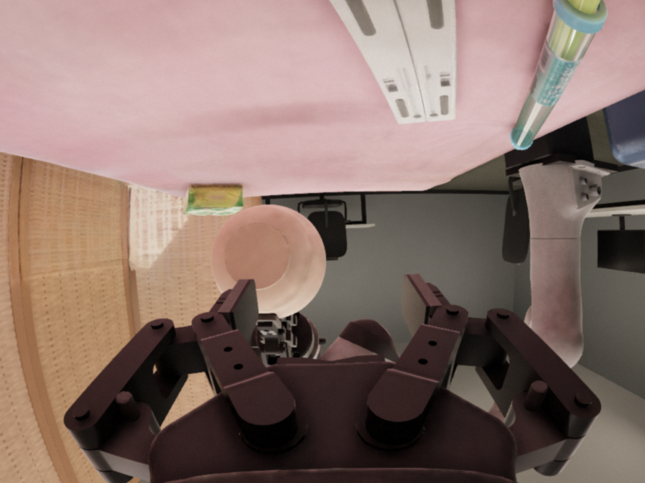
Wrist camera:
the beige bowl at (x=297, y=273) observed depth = 26.0 cm
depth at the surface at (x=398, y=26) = 14.3 cm
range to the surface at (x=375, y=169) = 60.8 cm
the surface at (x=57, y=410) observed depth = 50.2 cm
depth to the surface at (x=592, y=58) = 14.8 cm
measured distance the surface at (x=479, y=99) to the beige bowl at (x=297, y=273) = 24.4 cm
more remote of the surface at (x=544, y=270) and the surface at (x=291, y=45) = the surface at (x=544, y=270)
